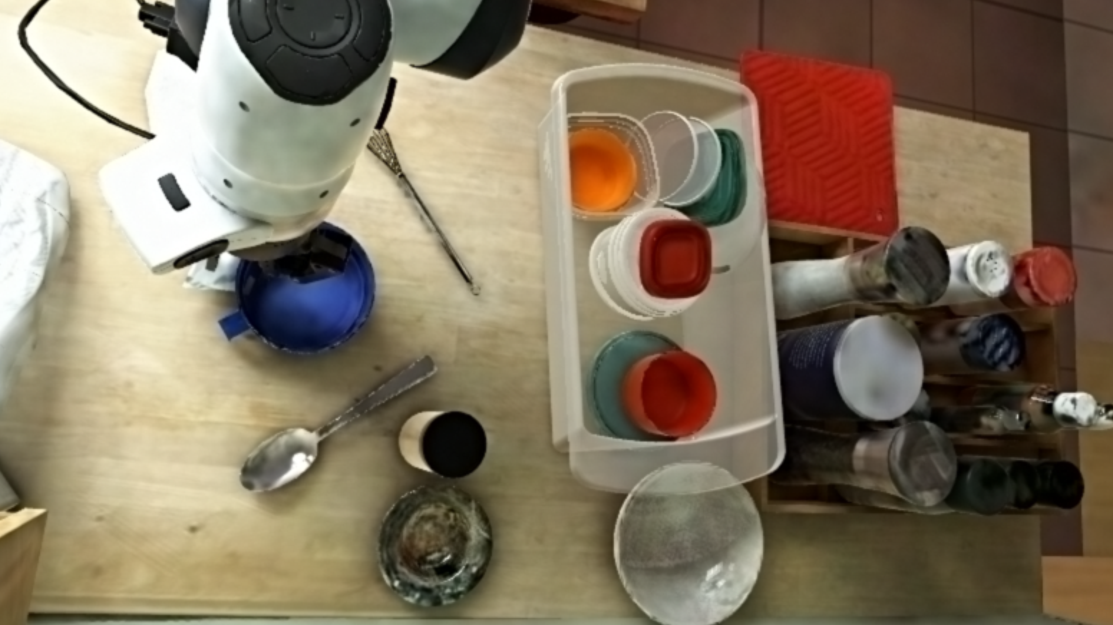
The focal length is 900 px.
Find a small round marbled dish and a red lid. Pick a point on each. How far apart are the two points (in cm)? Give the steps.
Small round marbled dish: pixel (456, 533), depth ≈ 75.5 cm
Red lid: pixel (663, 258), depth ≈ 75.4 cm
Offset across the image ≈ 29.0 cm
Depth offset = 75.5 - 75.4 = 0.1 cm
Distance = sqrt(offset across the image^2 + depth offset^2) = sqrt(29.0^2 + 0.1^2) = 29.0 cm
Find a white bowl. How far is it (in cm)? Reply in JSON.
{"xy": [677, 554], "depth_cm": 81.5}
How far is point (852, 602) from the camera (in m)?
0.876
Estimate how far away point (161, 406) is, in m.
0.699
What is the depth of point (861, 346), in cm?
74.1
